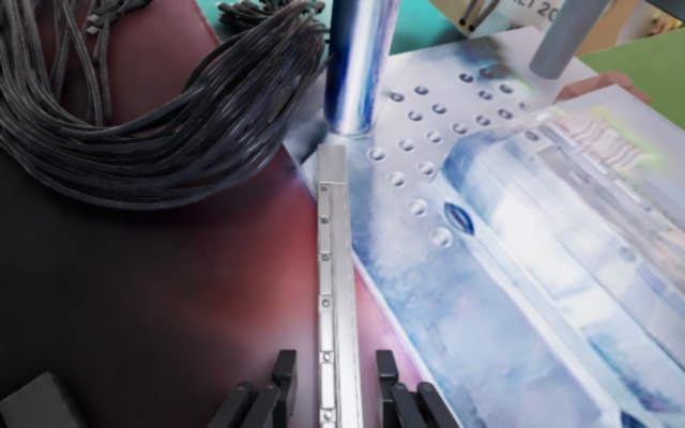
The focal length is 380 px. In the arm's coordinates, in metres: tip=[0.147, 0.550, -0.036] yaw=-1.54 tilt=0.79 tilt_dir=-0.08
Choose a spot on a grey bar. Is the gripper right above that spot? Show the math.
Grey bar: pixel (333, 193)
Going straight down, the gripper lands at: (333, 375)
Error right in the image: about -0.003 m
Error up in the image: about 0.097 m
Image right, in the arm's axes = (cos(yaw), sin(yaw)) = (cos(-1.54), sin(-1.54)) = (0.031, -1.000)
Image up, in the arm's axes = (-sin(yaw), cos(yaw)) = (1.000, 0.031)
Move = error right * image right + error up * image up = -0.003 * (0.031, -1.000) + 0.097 * (1.000, 0.031) = (0.097, 0.006) m
Goal = tip + move = (0.147, 0.550) + (0.097, 0.006) = (0.244, 0.556) m
Distance to move = sqrt(0.097^2 + 0.006^2) = 0.097 m
Lined up (within 0.02 m)? 0.097 >= 0.02, so no
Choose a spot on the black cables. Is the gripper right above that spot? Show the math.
Black cables: pixel (212, 85)
Going straight down, the gripper lands at: (333, 375)
Error right in the image: about -0.067 m
Error up in the image: about 0.113 m
Image right, in the arm's axes = (cos(yaw), sin(yaw)) = (cos(-1.54), sin(-1.54)) = (0.031, -1.000)
Image up, in the arm's axes = (-sin(yaw), cos(yaw)) = (1.000, 0.031)
Move = error right * image right + error up * image up = -0.067 * (0.031, -1.000) + 0.113 * (1.000, 0.031) = (0.111, 0.071) m
Goal = tip + move = (0.147, 0.550) + (0.111, 0.071) = (0.258, 0.621) m
Distance to move = sqrt(0.111^2 + 0.071^2) = 0.132 m
Lined up (within 0.02 m)? 0.132 >= 0.02, so no
